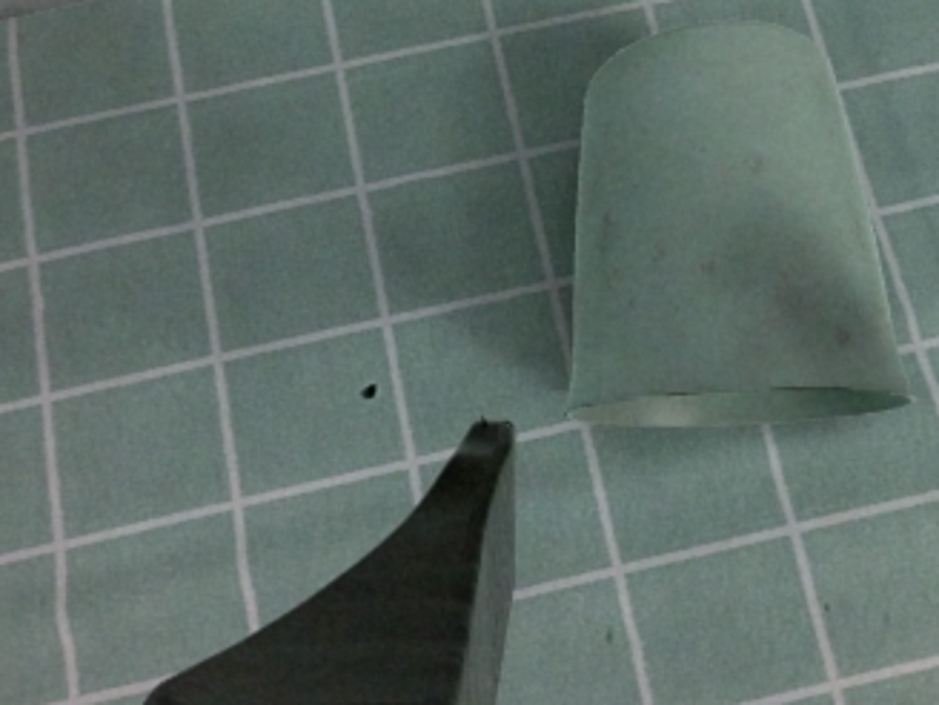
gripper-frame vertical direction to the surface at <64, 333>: Down.
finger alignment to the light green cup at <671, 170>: Left by 18 mm / up by 35 mm.
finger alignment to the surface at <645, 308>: Left by 24 mm / up by 11 mm.
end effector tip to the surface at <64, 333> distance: 203 mm.
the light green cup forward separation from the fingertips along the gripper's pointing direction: 53 mm.
